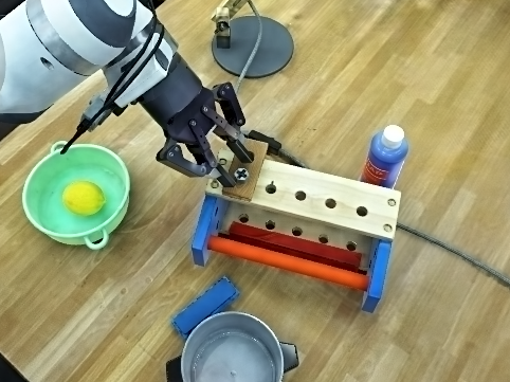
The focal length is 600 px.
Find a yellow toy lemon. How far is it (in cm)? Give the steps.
Pixel: (87, 200)
Edges: (69, 184), (96, 211)
Apparent span = sqrt((96 - 69)^2 + (211 - 184)^2) = 38 px
Physical span: about 5.5 cm
Distance from the camera = focal length * physical span / apparent span = 600 * 5.5 / 38 = 86.8 cm
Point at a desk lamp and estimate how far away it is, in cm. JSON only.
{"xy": [244, 32], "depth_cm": 110.8}
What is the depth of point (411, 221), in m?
0.893
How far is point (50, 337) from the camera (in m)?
0.807
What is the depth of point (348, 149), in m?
0.967
